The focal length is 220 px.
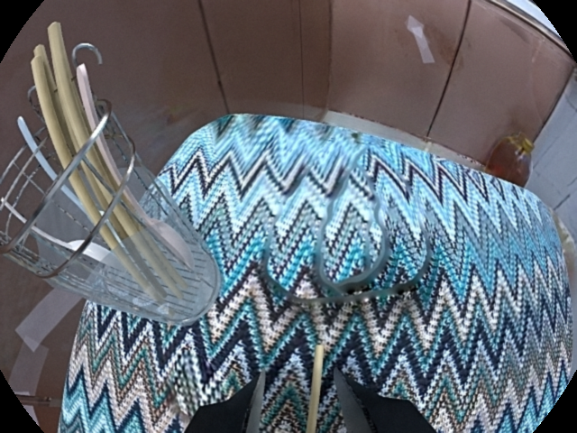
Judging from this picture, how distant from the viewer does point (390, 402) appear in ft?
0.115

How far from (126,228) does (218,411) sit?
11.1 centimetres

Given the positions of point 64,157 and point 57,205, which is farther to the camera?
point 57,205

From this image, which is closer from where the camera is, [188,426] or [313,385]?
[188,426]

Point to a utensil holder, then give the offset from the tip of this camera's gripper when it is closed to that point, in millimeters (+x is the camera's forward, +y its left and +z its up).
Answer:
[141, 283], offset (19, 73, 25)

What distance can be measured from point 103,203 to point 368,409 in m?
0.149

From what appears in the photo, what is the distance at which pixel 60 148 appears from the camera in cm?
6.9

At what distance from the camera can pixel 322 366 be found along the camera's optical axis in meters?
0.131

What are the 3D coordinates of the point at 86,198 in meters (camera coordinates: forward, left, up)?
(0.087, 0.110, 0.010)

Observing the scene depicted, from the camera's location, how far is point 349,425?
4.1 cm

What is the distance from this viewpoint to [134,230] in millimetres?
110

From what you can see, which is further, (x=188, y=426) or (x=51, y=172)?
(x=51, y=172)

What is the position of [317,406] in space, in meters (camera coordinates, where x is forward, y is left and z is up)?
(0.115, -0.020, -0.130)

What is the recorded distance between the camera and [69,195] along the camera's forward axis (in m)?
0.116

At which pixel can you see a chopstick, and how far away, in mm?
[315,382], 124 mm

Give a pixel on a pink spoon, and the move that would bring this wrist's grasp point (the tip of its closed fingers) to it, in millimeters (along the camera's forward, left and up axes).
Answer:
[83,79], offset (-19, 82, 108)

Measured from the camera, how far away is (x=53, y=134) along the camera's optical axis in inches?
2.49

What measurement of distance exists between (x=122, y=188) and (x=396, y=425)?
0.103 metres

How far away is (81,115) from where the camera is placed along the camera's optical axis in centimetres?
6.6
